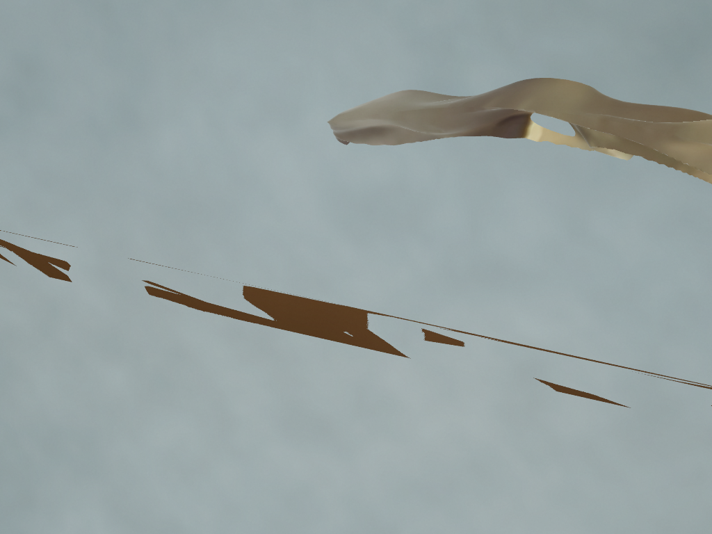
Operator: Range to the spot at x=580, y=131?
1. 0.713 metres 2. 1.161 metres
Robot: 2
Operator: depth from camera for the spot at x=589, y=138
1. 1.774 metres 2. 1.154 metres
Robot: 2
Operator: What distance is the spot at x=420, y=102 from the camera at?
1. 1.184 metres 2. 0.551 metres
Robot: 1
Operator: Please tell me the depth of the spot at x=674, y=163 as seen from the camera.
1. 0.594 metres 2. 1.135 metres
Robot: 2
